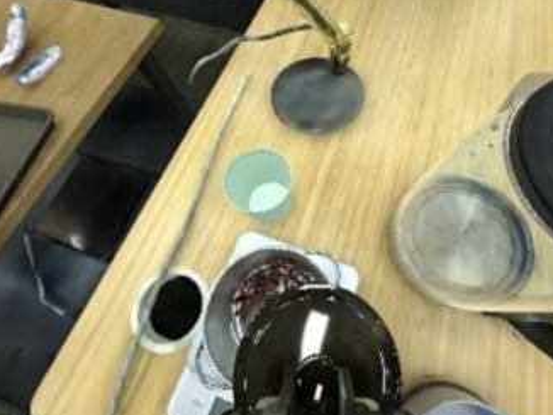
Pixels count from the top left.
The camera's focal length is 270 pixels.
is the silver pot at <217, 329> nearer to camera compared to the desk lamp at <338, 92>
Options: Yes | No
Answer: Yes
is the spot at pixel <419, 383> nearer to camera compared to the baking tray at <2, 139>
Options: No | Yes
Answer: Yes
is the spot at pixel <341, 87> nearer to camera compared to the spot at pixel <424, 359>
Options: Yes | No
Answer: No
